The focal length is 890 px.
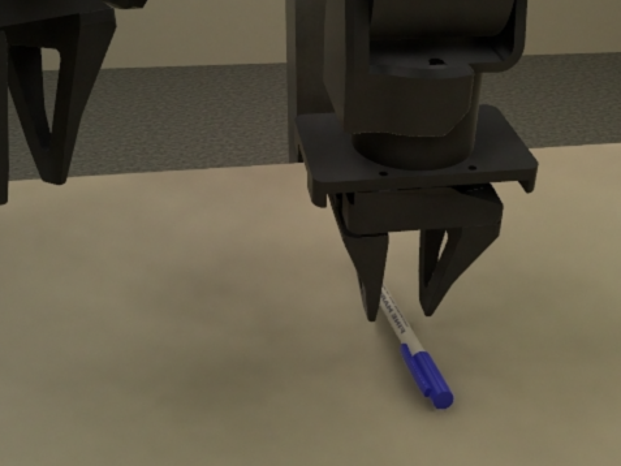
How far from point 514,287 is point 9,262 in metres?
0.30

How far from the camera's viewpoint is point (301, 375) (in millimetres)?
435

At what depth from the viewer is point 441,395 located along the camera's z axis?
0.40 metres

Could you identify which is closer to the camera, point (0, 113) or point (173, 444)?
point (0, 113)

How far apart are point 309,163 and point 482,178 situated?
0.250 ft

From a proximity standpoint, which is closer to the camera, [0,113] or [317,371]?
[0,113]

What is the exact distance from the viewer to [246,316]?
1.599 feet

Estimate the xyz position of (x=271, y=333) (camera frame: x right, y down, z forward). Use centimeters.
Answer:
(-2.0, 5.3, 47.1)

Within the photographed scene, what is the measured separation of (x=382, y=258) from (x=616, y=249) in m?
0.22

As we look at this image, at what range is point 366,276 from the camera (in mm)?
421

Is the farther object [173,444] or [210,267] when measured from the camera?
[210,267]

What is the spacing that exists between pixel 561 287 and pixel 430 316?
8.6cm

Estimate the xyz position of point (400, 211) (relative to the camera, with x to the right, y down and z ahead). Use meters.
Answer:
(0.040, -0.009, 0.394)

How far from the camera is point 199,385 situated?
0.43 metres

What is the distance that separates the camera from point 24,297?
1.677 feet

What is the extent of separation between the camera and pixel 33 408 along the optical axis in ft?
1.36

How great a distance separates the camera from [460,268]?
16.84 inches

